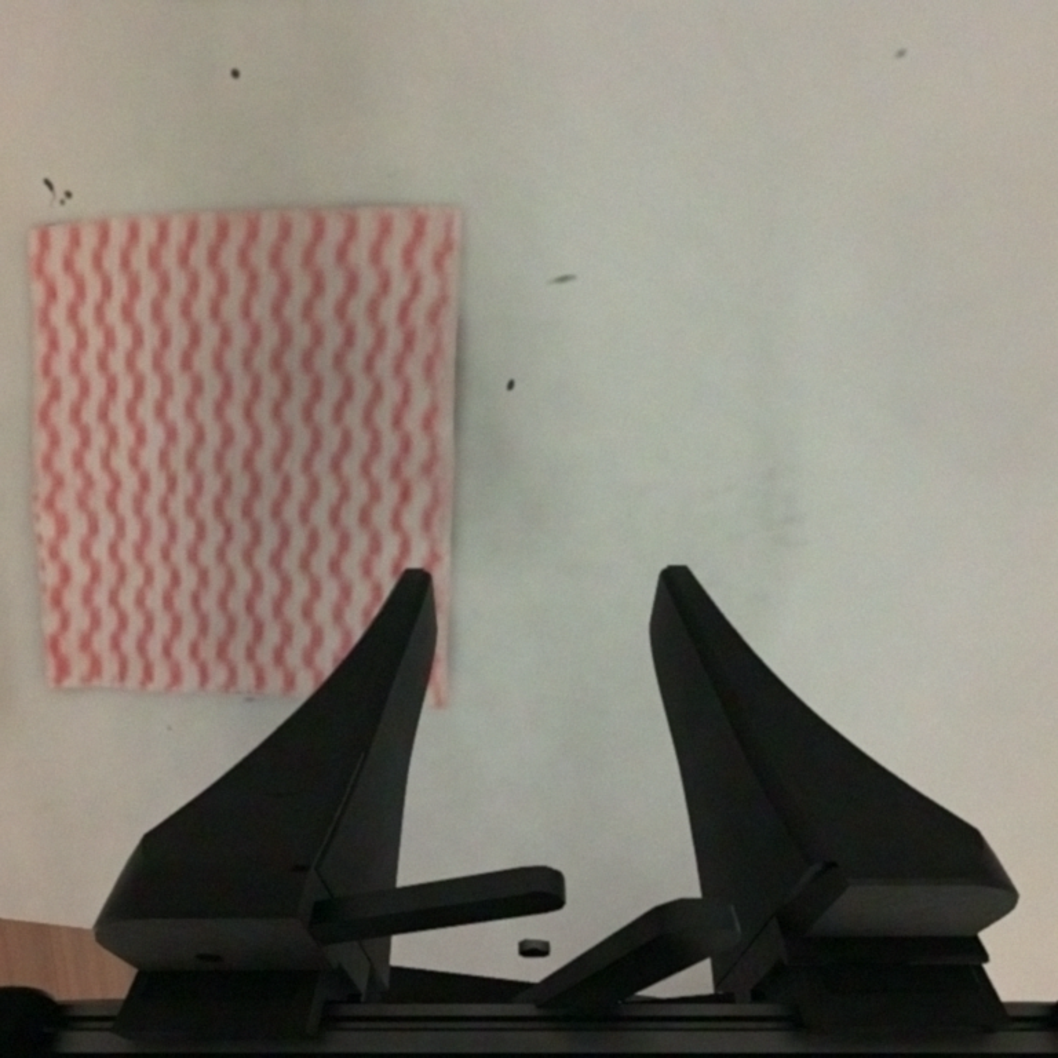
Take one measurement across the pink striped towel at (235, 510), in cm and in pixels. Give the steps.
Physical size ≈ 23.2 cm
Endpoints: (230, 692), (245, 210)
Apparent size = sqrt((245 - 230)^2 + (692 - 210)^2) = 482 px
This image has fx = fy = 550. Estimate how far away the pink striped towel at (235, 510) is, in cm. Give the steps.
Distance from the camera = focal length * physical size / apparent size = 550 * 23.2 / 482 = 26.5 cm
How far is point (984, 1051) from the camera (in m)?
0.065
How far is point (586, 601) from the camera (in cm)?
25.0
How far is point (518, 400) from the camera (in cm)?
24.7
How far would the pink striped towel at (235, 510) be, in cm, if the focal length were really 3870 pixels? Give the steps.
Distance from the camera = focal length * physical size / apparent size = 3870 * 23.2 / 482 = 186.3 cm
